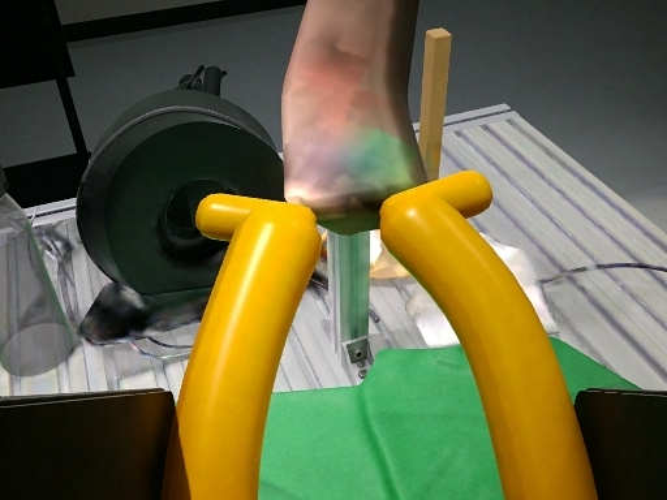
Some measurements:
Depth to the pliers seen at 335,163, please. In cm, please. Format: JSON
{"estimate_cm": 12.7}
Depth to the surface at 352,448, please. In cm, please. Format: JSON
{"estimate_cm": 58.9}
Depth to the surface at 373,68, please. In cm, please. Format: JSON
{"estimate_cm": 13.8}
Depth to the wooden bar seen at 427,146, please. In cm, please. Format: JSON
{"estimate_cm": 67.1}
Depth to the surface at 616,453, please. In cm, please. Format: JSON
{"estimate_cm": 9.2}
